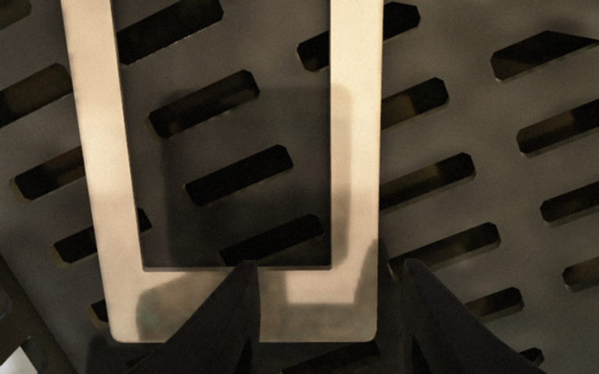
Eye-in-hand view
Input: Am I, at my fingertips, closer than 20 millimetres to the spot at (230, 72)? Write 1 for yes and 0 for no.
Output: 0
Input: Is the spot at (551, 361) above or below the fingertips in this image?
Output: below
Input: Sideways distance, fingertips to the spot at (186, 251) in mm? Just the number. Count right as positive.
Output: -38
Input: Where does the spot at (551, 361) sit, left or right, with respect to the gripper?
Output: right
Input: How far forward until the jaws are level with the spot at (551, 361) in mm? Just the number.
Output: 21
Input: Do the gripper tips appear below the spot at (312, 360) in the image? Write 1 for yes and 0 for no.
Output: 0
